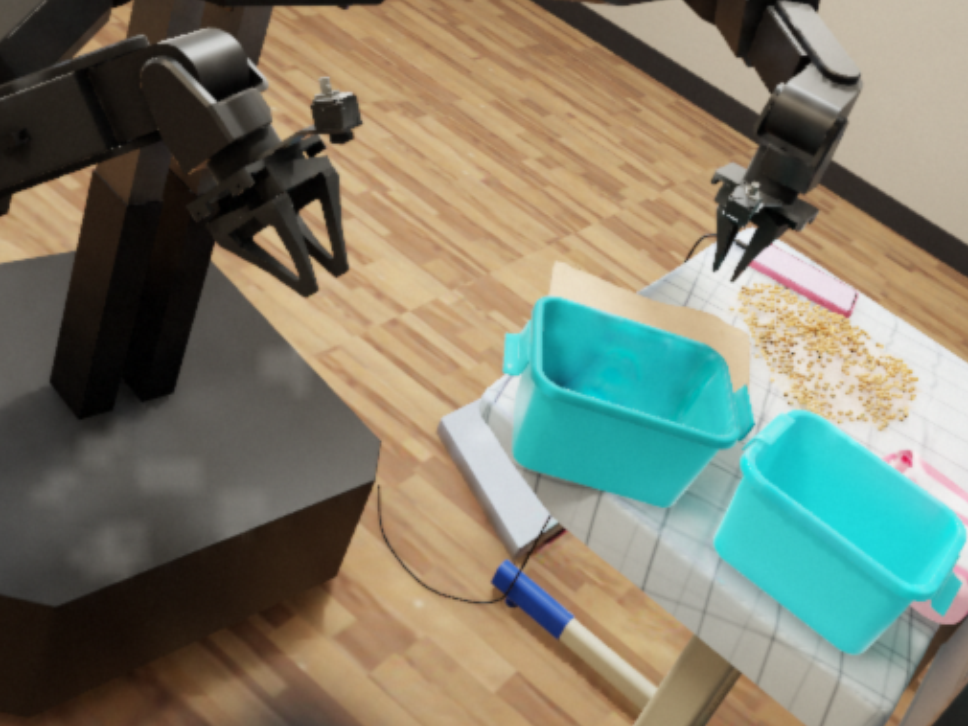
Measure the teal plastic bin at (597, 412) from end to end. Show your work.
Physical size ≈ 20.9 cm
Edge pixels: (502, 369), (736, 442)
Size in pixels = √((736 - 502)² + (442 - 369)²) = 245 px
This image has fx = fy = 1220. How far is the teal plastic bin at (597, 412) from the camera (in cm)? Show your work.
Depth = focal length × physical size / size in pixels = 1220 × 20.9 / 245 = 104.1 cm
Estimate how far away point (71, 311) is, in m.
1.583
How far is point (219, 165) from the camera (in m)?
0.880
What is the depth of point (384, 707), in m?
1.735
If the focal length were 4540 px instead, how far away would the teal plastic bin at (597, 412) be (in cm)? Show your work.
Depth = focal length × physical size / size in pixels = 4540 × 20.9 / 245 = 387.3 cm
